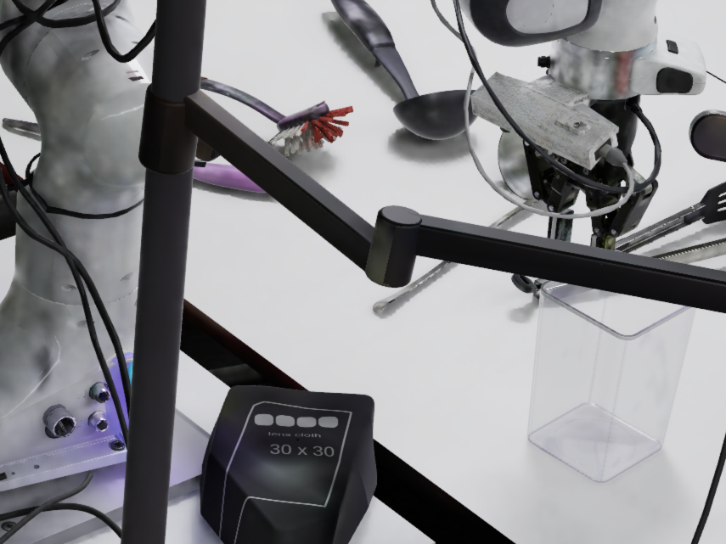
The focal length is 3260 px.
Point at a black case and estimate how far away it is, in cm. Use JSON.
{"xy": [275, 523], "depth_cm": 267.5}
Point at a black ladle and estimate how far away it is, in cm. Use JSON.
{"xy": [430, 113], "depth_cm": 331.5}
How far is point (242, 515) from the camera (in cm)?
271.3
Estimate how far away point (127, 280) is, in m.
2.752
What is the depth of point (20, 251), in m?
2.749
